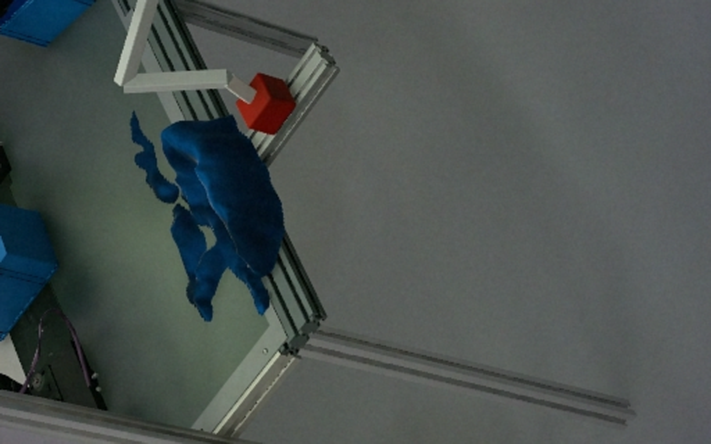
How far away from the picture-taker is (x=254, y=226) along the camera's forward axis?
4377 mm

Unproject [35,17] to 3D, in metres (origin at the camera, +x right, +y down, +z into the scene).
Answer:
(-0.559, -0.358, 4.942)

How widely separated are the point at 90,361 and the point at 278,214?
1.677 ft

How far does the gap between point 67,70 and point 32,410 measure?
955 millimetres

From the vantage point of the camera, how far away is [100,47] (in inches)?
192.59

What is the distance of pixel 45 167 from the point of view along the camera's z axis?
494.7 cm

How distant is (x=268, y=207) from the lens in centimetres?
440.2

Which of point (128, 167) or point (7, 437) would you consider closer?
point (7, 437)

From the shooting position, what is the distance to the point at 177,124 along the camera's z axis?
453.1cm

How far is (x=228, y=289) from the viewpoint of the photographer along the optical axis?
4467 mm

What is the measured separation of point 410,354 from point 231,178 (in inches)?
15.98

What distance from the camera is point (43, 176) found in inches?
194.63

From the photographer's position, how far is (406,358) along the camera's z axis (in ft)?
14.661

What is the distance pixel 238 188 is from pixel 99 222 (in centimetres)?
45.6

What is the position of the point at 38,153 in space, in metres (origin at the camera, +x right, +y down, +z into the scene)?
(-0.558, -0.121, 4.973)

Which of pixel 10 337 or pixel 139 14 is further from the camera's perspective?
pixel 10 337

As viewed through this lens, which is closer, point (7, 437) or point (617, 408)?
point (7, 437)

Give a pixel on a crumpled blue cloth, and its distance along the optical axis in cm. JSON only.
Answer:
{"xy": [225, 182], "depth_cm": 440.6}
